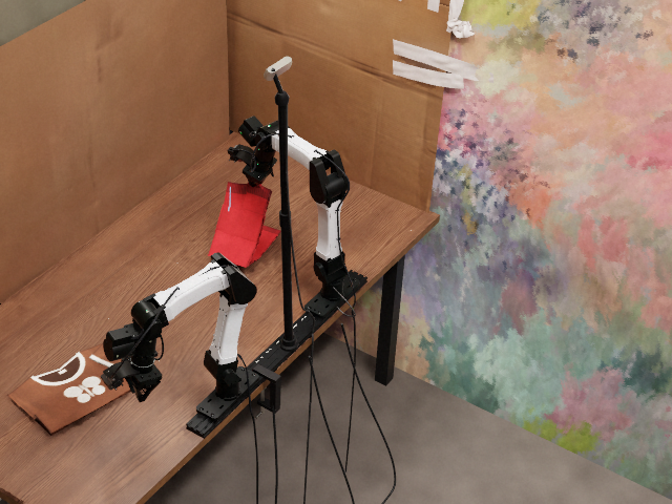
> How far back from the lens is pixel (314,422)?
about 4.38 meters
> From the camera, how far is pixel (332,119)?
about 4.12 meters
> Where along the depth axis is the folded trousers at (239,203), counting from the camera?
about 3.85 meters
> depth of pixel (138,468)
about 3.21 meters
